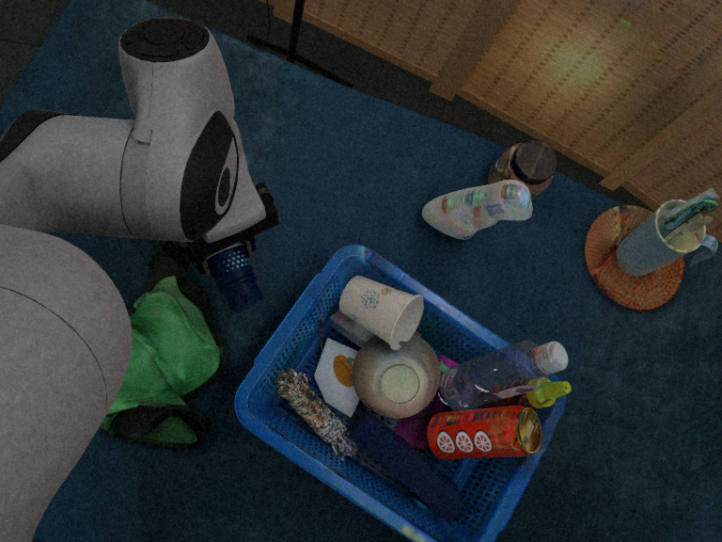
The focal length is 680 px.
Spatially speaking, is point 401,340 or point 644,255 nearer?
point 401,340

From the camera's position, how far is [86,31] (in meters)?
0.97

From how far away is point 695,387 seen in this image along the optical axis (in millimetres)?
1010

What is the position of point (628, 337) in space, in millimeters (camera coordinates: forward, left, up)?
(1010, -400, -99)

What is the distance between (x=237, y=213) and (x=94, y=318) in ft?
1.03

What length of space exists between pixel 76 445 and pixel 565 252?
0.84 metres

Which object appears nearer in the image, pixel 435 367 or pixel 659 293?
pixel 435 367

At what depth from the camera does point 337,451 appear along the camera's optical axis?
0.88 m

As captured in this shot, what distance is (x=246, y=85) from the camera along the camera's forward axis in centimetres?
99.5

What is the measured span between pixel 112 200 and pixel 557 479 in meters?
0.72

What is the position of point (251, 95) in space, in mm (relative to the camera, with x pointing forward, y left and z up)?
(992, 160, 257)

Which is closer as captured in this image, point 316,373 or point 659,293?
point 316,373

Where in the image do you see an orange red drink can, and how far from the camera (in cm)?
[486, 438], 82.1 cm

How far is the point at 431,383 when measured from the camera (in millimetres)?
860

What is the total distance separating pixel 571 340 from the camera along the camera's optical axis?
3.257ft

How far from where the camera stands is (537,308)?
99.5 cm

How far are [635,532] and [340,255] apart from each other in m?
0.57

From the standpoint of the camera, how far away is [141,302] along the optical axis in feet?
2.88
